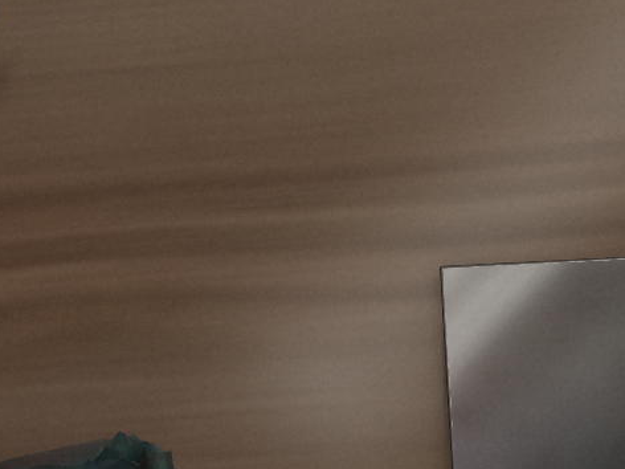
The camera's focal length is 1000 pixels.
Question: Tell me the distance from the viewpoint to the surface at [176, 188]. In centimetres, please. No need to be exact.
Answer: about 20 cm

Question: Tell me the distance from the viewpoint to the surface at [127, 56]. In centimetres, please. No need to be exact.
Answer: about 22 cm

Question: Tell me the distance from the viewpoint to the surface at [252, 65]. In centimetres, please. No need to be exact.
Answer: about 21 cm

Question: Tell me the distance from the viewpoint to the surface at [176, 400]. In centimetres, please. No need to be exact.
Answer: about 19 cm

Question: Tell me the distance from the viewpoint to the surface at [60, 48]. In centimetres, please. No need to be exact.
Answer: about 22 cm

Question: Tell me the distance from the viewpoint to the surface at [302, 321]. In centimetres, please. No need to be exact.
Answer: about 19 cm

